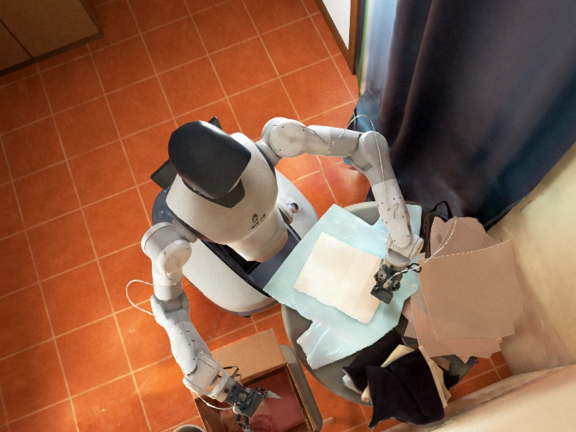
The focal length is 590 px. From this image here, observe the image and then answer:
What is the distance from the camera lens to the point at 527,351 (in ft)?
7.505

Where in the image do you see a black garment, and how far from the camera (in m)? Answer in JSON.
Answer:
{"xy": [403, 386], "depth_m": 1.781}

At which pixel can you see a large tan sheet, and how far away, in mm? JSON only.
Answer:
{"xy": [463, 288], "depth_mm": 1980}

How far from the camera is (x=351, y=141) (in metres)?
1.825

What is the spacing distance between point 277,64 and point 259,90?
18.2 cm

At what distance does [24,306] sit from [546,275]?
2308 millimetres

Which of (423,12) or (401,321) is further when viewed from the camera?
(401,321)

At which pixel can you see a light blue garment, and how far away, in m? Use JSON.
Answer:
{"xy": [348, 339], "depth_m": 1.986}

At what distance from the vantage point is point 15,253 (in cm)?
290.9

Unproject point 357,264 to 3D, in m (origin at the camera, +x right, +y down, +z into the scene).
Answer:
(0.241, 0.170, 2.056)

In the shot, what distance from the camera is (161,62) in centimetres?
319.2

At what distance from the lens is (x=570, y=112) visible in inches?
51.30

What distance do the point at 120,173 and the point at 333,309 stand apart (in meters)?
1.516

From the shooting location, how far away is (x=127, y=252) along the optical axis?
2.870 meters

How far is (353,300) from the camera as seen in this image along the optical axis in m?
2.018

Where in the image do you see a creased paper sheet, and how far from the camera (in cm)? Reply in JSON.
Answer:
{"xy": [346, 278], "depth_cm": 204.6}

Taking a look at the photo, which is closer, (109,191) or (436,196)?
(436,196)

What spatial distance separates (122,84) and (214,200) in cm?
180.5

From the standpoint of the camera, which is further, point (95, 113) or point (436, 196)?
point (95, 113)

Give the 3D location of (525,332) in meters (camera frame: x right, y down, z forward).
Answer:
(0.891, 0.436, 2.230)

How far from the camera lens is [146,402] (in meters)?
2.646
